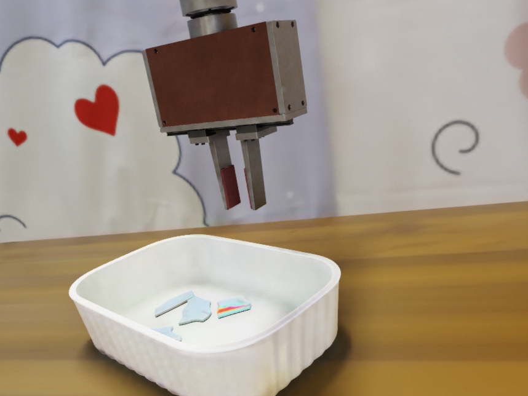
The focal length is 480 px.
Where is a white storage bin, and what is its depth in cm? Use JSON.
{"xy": [114, 310], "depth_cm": 50.0}
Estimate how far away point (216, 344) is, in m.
0.430
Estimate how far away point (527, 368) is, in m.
0.342
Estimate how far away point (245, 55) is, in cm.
41.4
